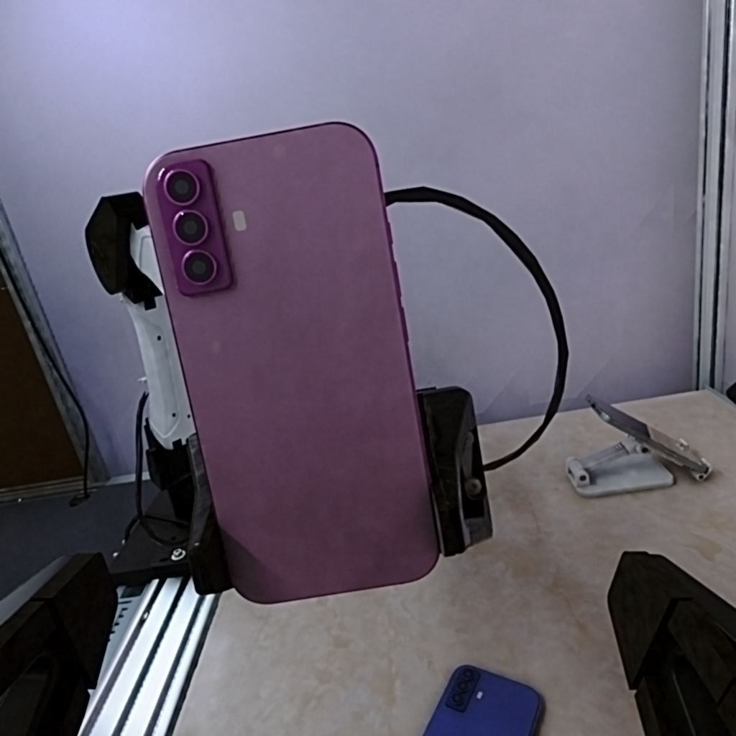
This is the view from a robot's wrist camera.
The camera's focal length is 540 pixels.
how far apart the folding stand seen at (590, 476) and the silver phone seen at (658, 436)
Report lengths in millimetres. Reply in plain English.

approx 92 mm

Tell me how far into the scene the folding stand seen at (590, 476) sits, measured from the camera. Report lengths in millimetres. Reply in plain English.

I'd estimate 667 mm.

Depth to the purple phone seen at (330, 451), please. Report lengths in millimetres. Reply in plain English.

It's roughly 171 mm from the lens.

